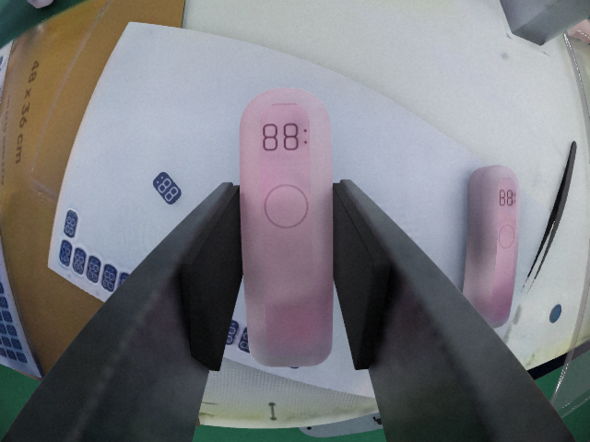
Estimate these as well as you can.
State whether the dark grey tweezers appears left or right of the gripper.
a: right
b: left
-> a
How much do the fingers need to go left or right to get in line with the pink case at (484, 190)?
a: right 10.3cm
b: left 10.3cm
-> a
Sideways, where's the display sticker at (161, 185) compared to the fingertips?
a: left 6.9cm
b: right 6.9cm
-> a
camera to the dark grey tweezers distance pls
a: 14.6cm
b: 9.8cm
-> a
up or down, gripper frame, gripper line to the pink case at (484, 190), how far
(in cm)
-> up 0.5cm
how much further does the gripper need to advance to be level with the display sticker at (161, 185)
a: 4.9cm
b: 2.9cm
c: 8.4cm
-> a
Given the gripper's current pointing direction, how far ahead of the fingertips is the pink case at (484, 190)?
a: 9.0cm
b: 15.4cm
c: 3.1cm
d: 5.3cm
-> c
